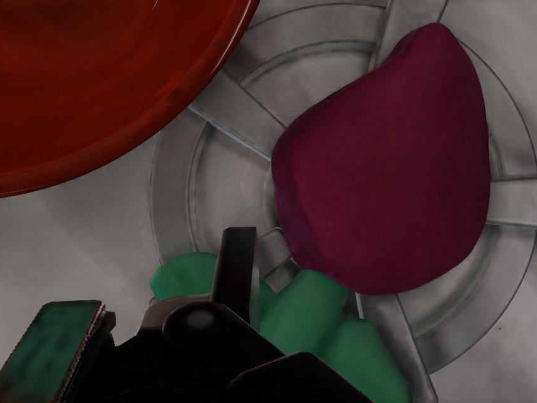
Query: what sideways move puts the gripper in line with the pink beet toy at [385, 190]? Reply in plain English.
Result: In the left-right direction, the pink beet toy at [385, 190] is displaced from the claw by 5 millimeters left.
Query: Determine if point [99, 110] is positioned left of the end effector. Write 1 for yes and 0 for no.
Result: 1
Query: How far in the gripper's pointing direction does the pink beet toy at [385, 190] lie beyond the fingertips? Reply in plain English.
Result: The approach depth from the fingertips to the pink beet toy at [385, 190] is about 29 millimeters.
